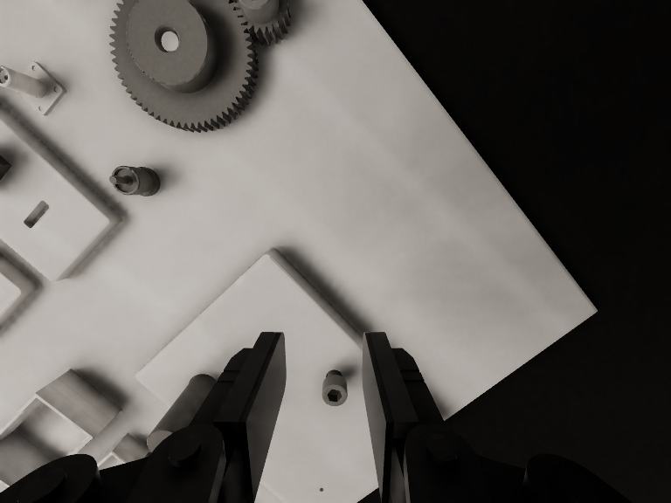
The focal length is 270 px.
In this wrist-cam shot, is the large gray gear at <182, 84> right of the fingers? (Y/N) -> N
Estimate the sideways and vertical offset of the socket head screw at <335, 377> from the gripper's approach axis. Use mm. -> right 4 mm, down 40 mm
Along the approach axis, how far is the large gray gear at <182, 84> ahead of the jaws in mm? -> around 53 mm
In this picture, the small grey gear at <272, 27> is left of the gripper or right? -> left
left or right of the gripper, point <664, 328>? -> right
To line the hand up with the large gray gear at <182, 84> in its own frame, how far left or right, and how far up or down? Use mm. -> left 61 mm, up 98 mm
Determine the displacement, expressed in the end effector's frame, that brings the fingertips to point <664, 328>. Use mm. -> right 204 mm, down 29 mm, forward 75 mm
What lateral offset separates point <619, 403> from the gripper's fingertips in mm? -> right 188 mm
